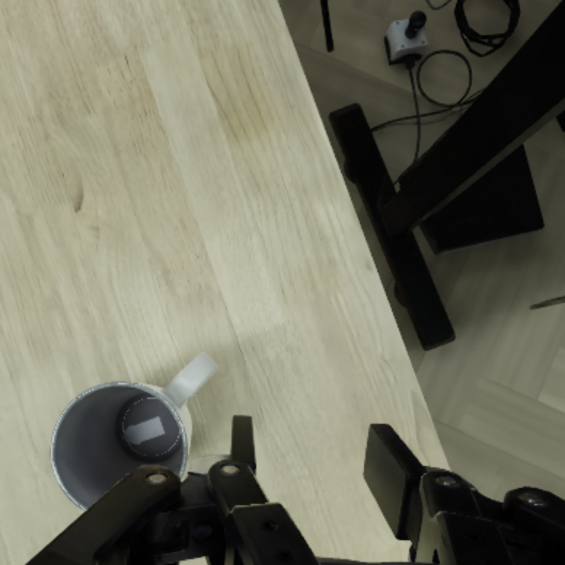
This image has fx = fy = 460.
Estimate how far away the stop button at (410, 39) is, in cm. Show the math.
Actual size ≈ 9.8 cm
Opposite edges: (384, 42), (427, 38)
Size in pixels = √((427 - 384)² + (42 - 38)²) = 43 px
Distance = focal length · actual size / size in pixels = 460 · 9.8 / 43 = 104.8 cm
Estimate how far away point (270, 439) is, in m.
0.406
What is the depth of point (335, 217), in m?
0.414
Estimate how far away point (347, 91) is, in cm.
113.1
